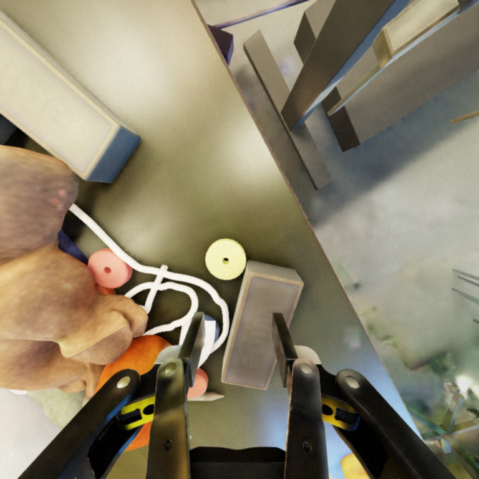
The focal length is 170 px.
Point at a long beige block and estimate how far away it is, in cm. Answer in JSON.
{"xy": [38, 89], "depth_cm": 11.0}
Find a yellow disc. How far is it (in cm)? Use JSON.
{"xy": [229, 251], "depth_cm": 15.7}
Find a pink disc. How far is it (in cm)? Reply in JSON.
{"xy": [110, 264], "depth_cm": 16.1}
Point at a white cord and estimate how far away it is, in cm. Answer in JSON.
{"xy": [226, 325], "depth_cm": 17.7}
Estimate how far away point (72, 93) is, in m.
0.11
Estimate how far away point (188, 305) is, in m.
0.18
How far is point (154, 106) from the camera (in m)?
0.14
